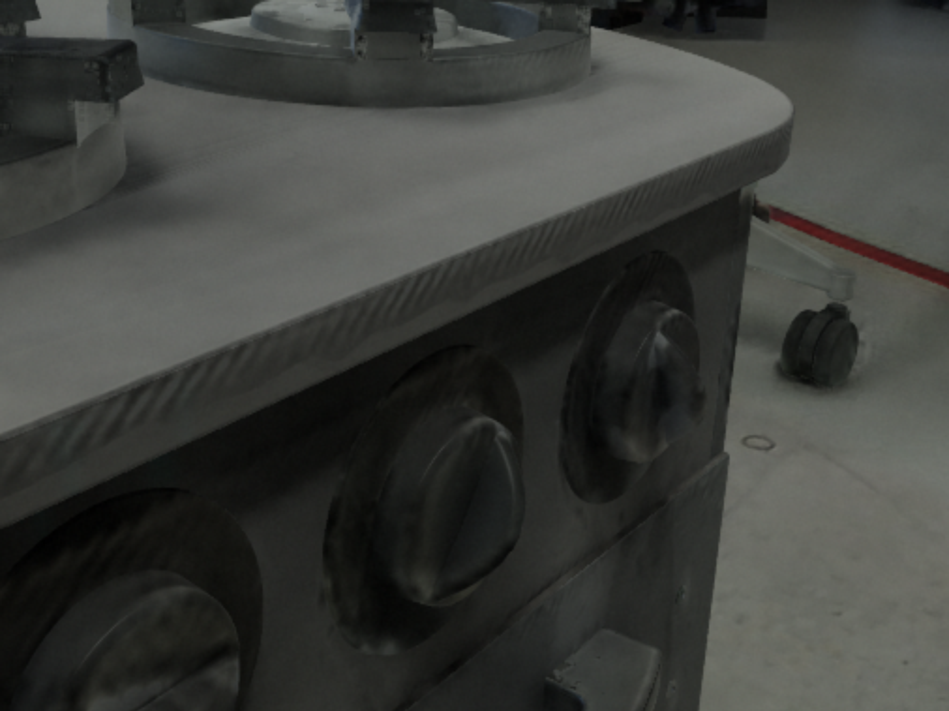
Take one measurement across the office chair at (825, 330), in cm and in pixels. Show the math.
True size: about 8.1 cm
Edge pixels: (810, 379), (834, 302)
Size in the image = sqrt((834 - 810)^2 + (379 - 302)^2) = 81 px
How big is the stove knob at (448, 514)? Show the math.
True size: about 3.6 cm
Edge pixels: (406, 600), (496, 420)
Size in the image = sqrt((496 - 406)^2 + (600 - 420)^2) = 201 px
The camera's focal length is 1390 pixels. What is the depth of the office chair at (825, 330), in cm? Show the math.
Depth = focal length * true size / size in the image = 1390 * 8.1 / 81 = 139.0 cm
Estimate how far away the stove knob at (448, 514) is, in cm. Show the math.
Depth = focal length * true size / size in the image = 1390 * 3.6 / 201 = 24.9 cm
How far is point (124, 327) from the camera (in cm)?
19.7
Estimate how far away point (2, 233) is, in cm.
22.7
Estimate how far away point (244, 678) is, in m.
0.224
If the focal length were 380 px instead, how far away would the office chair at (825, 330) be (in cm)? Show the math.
Depth = focal length * true size / size in the image = 380 * 8.1 / 81 = 38.0 cm
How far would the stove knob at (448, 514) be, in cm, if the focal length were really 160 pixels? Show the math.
Depth = focal length * true size / size in the image = 160 * 3.6 / 201 = 2.9 cm
